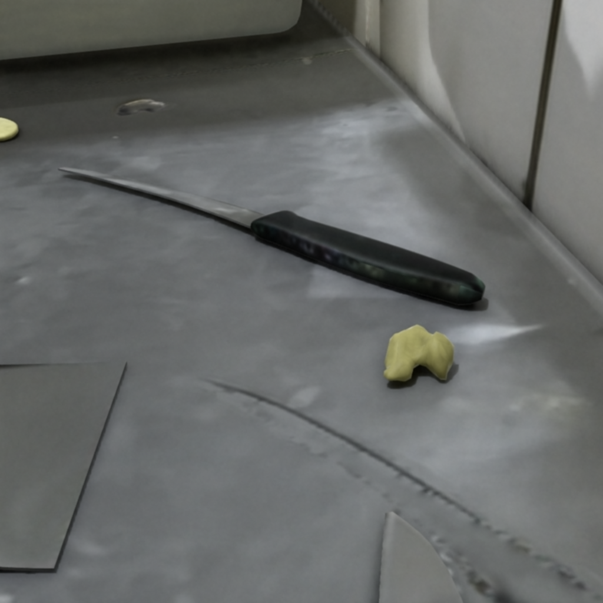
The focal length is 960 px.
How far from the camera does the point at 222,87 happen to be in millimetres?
565

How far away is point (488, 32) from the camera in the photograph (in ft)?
1.442

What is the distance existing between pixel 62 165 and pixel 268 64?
180 mm

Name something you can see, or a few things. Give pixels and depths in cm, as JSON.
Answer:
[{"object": "small yellow cheese scrap", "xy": [425, 353], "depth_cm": 31.9}, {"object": "black handled knife", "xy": [331, 245], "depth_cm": 38.0}]

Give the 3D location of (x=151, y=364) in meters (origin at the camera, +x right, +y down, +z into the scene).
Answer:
(-0.052, 0.022, 0.330)

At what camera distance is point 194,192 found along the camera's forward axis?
445 mm

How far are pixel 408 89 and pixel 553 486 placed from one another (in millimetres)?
323

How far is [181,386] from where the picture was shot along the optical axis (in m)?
0.320

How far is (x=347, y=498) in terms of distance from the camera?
0.274 meters

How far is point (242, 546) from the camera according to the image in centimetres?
25.9

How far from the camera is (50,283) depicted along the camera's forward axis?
0.376 meters

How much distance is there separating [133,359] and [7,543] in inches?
3.56

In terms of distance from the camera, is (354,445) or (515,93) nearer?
(354,445)

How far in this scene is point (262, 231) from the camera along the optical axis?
39.9 centimetres

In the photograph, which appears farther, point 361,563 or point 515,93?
point 515,93

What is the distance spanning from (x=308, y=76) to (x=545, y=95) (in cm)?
21.2

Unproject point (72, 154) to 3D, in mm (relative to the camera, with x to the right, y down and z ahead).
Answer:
(-116, -74, 483)

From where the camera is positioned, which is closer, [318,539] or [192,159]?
[318,539]
